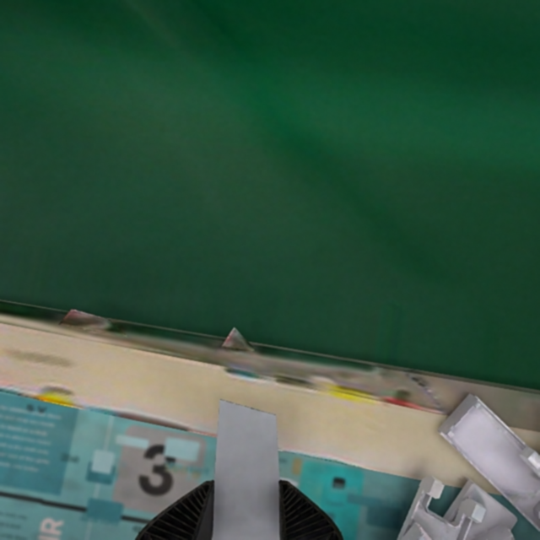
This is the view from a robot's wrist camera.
[request] Find the depth of the pronged grey tray @ (422,499).
[reply] Approx. 197 mm.
[request] Depth comparison between pixel (283,506) and pixel (477,5): which is farther?
[reply] Pixel (477,5).
[request] dist the pronged grey tray @ (422,499) to pixel (387,115)?
[reply] Approx. 299 mm.
[request] please estimate depth for pixel (374,247)
[reply] Approx. 248 mm.
[request] Distance, pixel (18,239) to pixel (151,225)?
[reply] Approx. 113 mm.
